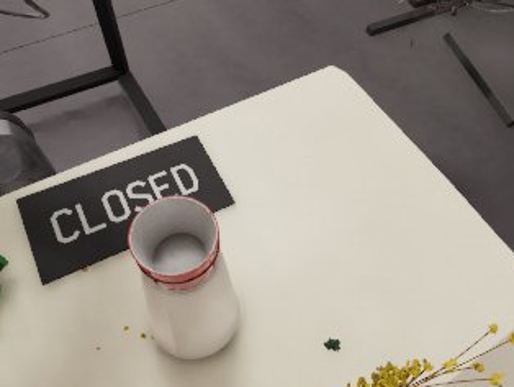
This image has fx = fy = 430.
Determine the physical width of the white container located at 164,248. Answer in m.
I'd say 0.054 m.
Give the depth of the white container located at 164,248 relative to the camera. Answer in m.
Around 0.290 m.
